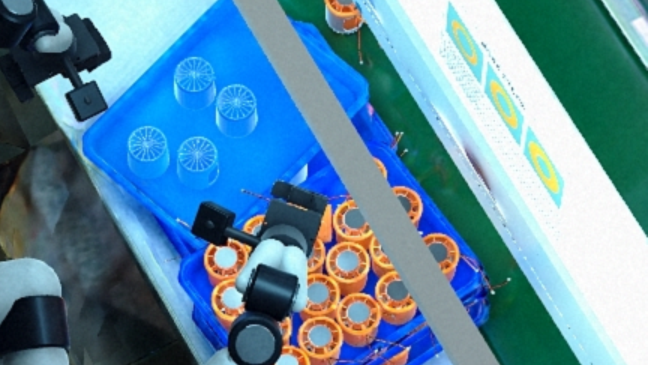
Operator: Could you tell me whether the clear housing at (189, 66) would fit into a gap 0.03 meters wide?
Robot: no
